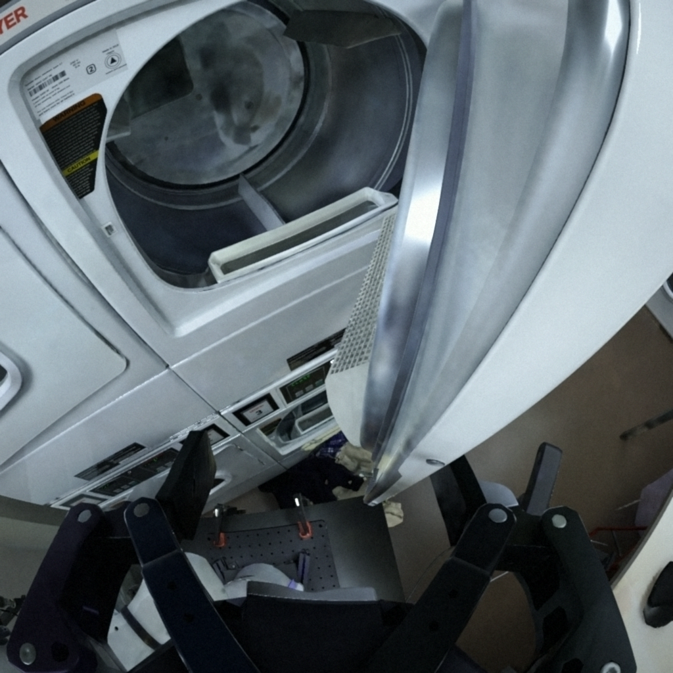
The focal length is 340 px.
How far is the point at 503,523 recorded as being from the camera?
0.073 metres

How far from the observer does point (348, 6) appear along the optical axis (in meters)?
0.437

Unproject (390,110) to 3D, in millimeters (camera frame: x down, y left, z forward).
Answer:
(-520, -123, 648)

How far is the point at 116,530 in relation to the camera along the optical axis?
0.236ft

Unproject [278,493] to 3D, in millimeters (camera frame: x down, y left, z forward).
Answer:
(781, 286, 1541)

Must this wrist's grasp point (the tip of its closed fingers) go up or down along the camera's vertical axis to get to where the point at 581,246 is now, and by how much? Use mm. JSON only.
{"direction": "up", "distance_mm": 45}

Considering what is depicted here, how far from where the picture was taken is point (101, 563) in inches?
2.89

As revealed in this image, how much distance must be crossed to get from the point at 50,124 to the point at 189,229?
0.585 m

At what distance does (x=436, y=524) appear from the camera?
5.210 ft

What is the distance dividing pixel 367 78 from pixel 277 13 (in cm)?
34.1

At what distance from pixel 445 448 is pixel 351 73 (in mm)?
918

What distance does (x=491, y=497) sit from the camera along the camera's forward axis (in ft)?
0.289

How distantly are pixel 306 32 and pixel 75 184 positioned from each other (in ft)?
2.006

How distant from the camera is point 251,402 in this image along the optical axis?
0.871 metres

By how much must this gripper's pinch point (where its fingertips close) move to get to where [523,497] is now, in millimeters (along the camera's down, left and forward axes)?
(191, -272, 258)

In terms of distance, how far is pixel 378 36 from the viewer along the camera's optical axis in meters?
0.424

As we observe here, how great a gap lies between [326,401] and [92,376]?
1305 mm

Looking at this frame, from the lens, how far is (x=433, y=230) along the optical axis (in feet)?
0.385

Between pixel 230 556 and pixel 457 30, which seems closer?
pixel 457 30

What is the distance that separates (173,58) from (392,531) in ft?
7.034

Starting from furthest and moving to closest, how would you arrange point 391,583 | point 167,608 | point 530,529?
point 391,583
point 530,529
point 167,608

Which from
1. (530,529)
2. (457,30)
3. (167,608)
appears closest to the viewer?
(167,608)

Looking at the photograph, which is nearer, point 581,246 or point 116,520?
point 581,246

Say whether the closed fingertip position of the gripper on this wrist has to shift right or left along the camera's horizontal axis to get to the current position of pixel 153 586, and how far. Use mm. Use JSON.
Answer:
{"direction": "left", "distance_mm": 34}

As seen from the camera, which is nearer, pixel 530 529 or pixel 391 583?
pixel 530 529

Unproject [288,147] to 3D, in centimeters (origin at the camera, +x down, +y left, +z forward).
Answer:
(-60.8, 15.3, 96.2)

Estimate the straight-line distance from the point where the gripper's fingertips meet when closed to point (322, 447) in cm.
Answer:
152.7
